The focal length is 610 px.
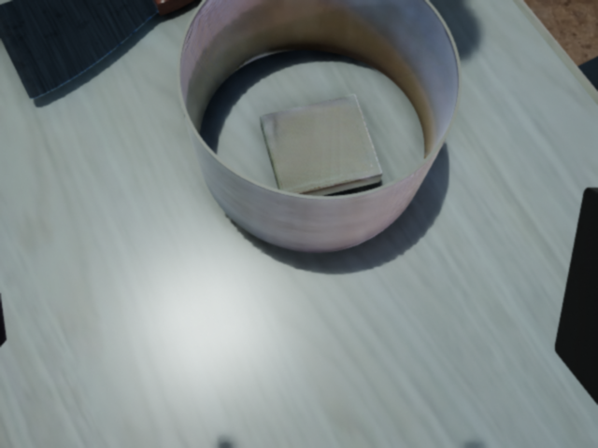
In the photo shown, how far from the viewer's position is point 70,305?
0.884 ft

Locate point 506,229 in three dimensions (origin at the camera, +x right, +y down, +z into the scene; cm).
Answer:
(9.8, 0.2, 28.7)

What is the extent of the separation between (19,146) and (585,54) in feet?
4.861

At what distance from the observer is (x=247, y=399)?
258 mm

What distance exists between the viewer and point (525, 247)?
28.4 centimetres

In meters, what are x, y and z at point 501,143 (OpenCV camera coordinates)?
(0.101, -0.040, 0.302)

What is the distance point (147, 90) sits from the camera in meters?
0.307

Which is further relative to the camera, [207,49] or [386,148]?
[386,148]

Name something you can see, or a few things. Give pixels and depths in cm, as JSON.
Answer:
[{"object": "small block", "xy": [343, 152], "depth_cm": 28.6}]

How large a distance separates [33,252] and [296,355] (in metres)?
0.129

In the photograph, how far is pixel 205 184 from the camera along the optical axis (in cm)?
29.1

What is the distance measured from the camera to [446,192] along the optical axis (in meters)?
0.292

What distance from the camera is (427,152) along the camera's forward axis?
11.44 inches

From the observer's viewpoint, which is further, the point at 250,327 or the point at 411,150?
the point at 411,150

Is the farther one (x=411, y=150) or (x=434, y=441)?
(x=411, y=150)

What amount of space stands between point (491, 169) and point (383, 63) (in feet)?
0.249

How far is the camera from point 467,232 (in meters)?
0.286

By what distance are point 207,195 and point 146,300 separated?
57 millimetres
